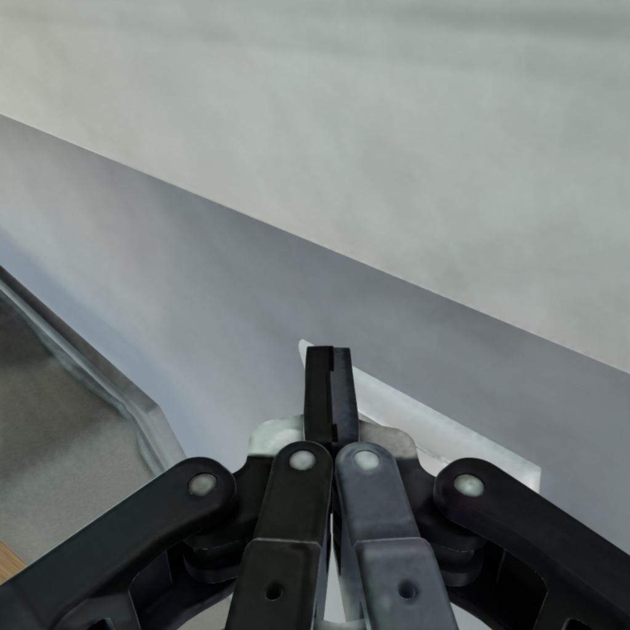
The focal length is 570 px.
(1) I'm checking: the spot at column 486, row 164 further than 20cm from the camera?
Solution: nope
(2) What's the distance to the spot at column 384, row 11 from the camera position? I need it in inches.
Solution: around 3.8in
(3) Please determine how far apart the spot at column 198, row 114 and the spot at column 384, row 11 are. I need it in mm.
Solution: around 78mm
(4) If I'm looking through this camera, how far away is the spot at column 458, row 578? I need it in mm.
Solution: around 108mm
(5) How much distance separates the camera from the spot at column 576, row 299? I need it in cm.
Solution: around 10.1cm
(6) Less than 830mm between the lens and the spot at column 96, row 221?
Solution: yep
